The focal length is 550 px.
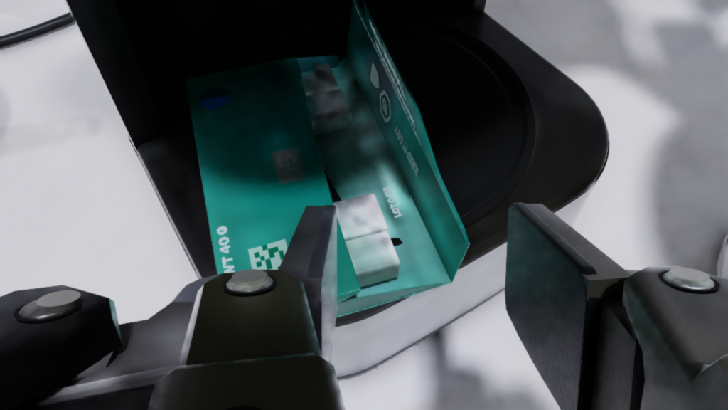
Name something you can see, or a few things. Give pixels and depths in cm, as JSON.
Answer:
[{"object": "black power cord", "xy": [17, 35], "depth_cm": 27.6}]

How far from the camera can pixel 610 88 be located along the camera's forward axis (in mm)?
260

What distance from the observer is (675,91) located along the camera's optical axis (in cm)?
25.9

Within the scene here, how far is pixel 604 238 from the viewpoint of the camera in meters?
0.209

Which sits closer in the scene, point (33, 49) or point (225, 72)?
point (225, 72)

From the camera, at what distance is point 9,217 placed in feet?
0.704

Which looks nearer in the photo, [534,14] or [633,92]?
[633,92]

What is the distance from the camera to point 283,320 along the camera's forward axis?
51mm

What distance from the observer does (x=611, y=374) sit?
2.56 inches

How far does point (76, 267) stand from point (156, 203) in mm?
37

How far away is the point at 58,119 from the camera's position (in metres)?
0.247

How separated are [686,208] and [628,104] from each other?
0.060 m

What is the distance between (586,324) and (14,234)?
214 millimetres

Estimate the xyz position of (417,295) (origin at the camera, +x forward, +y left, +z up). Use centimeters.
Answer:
(14.8, -1.4, -2.4)

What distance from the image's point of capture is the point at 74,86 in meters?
0.260

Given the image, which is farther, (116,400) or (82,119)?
(82,119)

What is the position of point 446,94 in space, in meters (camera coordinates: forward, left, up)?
(0.188, -0.028, 0.038)

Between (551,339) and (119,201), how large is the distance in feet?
0.615
